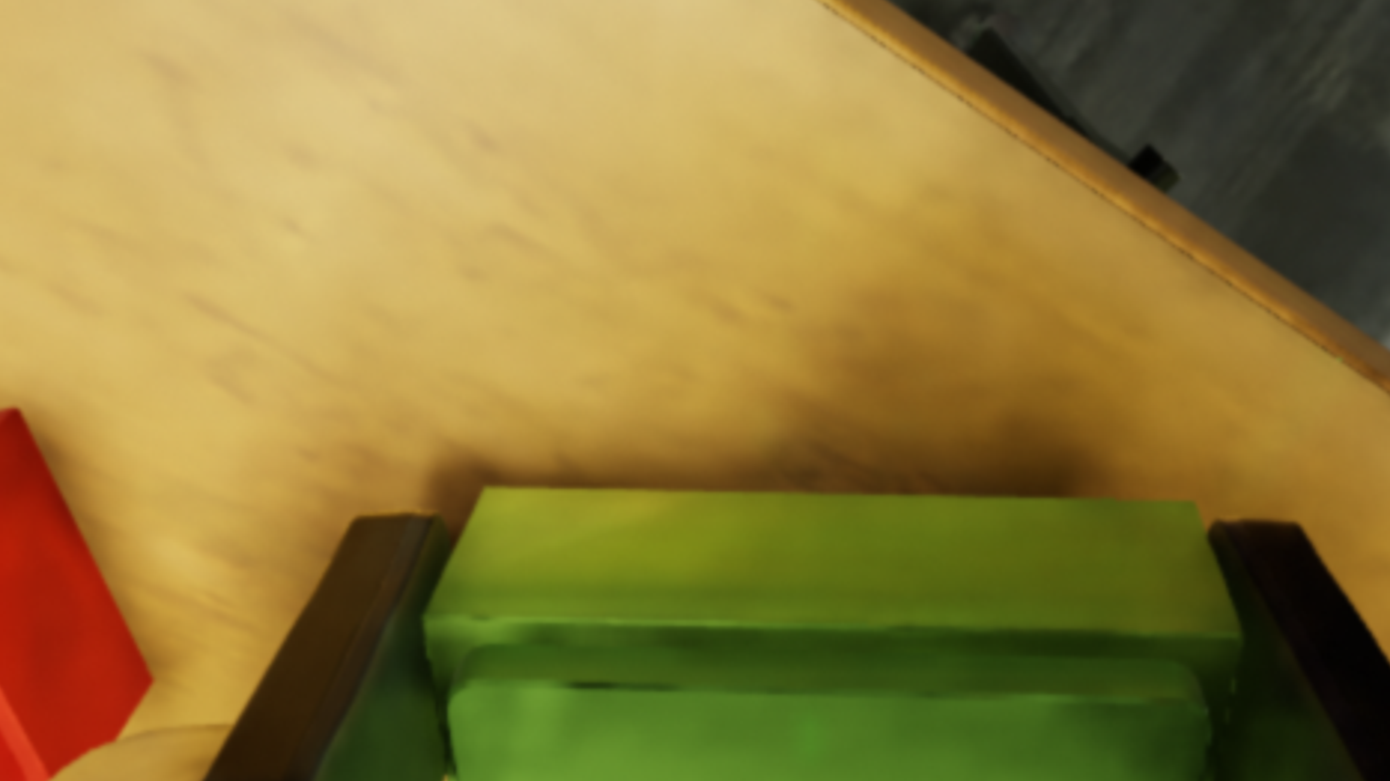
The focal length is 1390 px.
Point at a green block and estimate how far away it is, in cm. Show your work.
Pixel: (609, 642)
Edge pixels: (435, 697), (1225, 727)
Size in pixels = sqrt((1225 - 435)**2 + (727 - 697)**2) = 791 px
True size ~ 6.0 cm
Distance = focal length * true size / size in pixels = 1390 * 6.0 / 791 = 10.5 cm
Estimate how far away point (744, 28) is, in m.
0.111
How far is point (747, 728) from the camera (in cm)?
10.6
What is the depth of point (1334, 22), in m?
0.952
